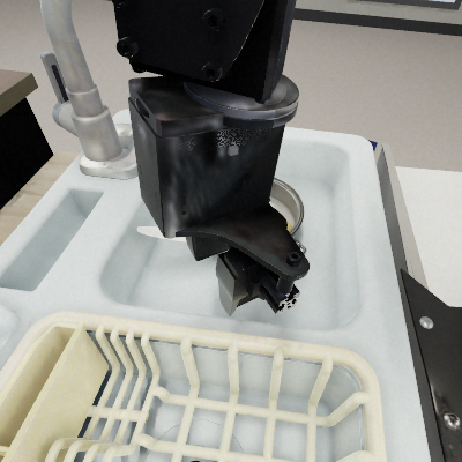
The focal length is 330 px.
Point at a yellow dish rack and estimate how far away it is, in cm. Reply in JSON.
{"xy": [65, 379], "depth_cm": 16.9}
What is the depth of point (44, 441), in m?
0.16
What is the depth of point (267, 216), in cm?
13.8
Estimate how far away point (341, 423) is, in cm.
19.0
